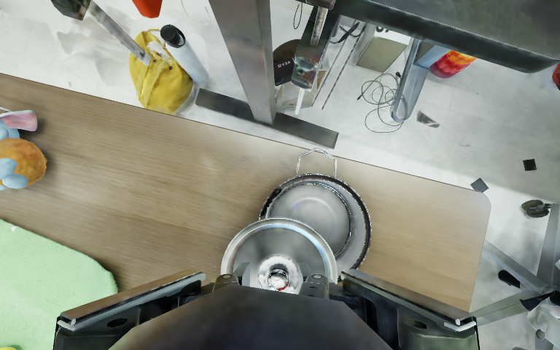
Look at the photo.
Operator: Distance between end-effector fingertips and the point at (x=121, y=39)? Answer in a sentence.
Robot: The point at (x=121, y=39) is located 0.365 metres from the end effector's fingertips.
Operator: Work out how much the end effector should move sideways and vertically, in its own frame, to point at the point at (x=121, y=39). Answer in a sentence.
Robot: In the gripper's frame, pointing the fingers straight at the point at (x=121, y=39) calls for a shift of 0.214 metres left and 0.280 metres up.
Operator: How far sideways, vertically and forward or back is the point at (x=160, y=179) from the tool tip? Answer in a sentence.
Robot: The gripper-frame move from the fingertips to the point at (x=160, y=179) is 0.116 metres left, 0.079 metres up and 0.043 metres forward.
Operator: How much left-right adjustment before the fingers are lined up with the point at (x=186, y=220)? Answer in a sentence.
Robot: Taken left-right from the claw, the point at (x=186, y=220) is located 0.090 metres left.
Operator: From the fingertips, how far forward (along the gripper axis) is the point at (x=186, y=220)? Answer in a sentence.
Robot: The fingertips would draw even with the point at (x=186, y=220) after a forward move of 0.047 metres.
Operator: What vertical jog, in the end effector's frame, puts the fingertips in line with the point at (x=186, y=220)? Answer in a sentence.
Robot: In the gripper frame, the vertical correction needed to align with the point at (x=186, y=220) is 0.038 metres up.
